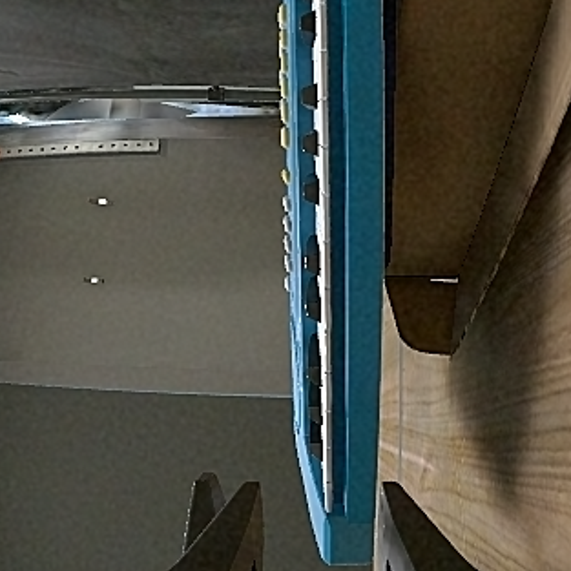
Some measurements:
Prompt: Depth of the blue keyboard at (342, 50) from the viewer?
(A) 0.19 metres
(B) 0.36 metres
Response: A

Prompt: Estimate the real-world distance between the spot at (418, 216) and the blue keyboard at (342, 50).
(A) 0.13 metres
(B) 0.19 metres
(C) 0.28 metres
Response: A

Prompt: Does the spot at (489, 174) appear deeper in the image than the spot at (250, 329)?
(A) No
(B) Yes
Response: A

Prompt: please estimate depth for the spot at (473, 101)
(A) 0.10 metres
(B) 0.16 metres
(C) 0.36 metres
(D) 0.24 metres
Response: D

Prompt: What's the range from the camera to the spot at (418, 216)?
(A) 0.30 metres
(B) 0.64 metres
(C) 1.35 metres
(D) 0.14 metres
Response: A

Prompt: the spot at (411, 435) further from lens than the spot at (106, 462)
(A) Yes
(B) No
Response: B

Prompt: How far does the camera sit from the spot at (177, 356)?
(A) 5.70 metres
(B) 1.98 metres
(C) 3.36 metres
Response: B

